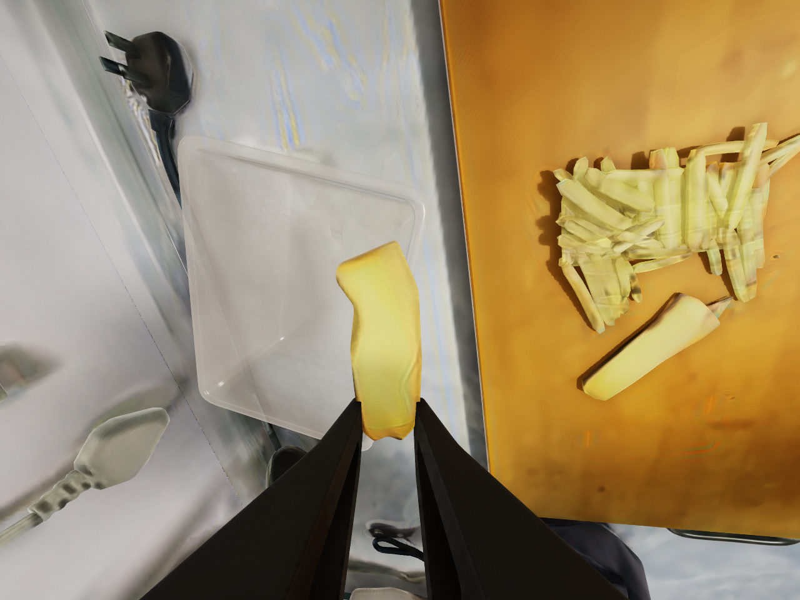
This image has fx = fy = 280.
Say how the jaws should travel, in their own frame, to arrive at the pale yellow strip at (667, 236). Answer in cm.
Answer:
right 13.7 centimeters, then up 5.6 centimeters, then forward 5.2 centimeters
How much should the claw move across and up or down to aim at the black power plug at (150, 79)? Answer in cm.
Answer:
left 14.6 centimeters, then up 14.0 centimeters
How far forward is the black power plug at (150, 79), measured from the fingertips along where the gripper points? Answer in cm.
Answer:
about 13.2 centimeters
